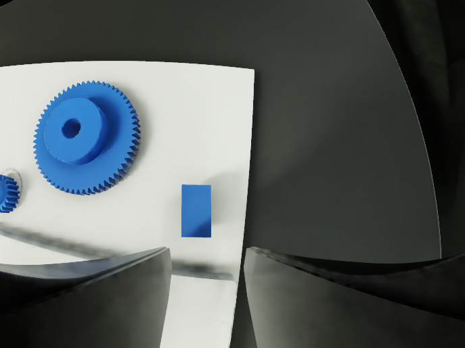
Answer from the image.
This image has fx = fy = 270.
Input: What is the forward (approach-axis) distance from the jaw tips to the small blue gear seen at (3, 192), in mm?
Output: 33
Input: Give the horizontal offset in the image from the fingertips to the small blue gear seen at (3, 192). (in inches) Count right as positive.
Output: -4.5
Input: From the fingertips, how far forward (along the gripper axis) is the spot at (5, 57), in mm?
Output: 115
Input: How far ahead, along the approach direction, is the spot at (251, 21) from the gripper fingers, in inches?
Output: 4.8
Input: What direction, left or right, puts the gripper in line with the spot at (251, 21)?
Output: right
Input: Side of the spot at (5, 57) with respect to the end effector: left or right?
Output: left
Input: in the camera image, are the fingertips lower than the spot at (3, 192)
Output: yes
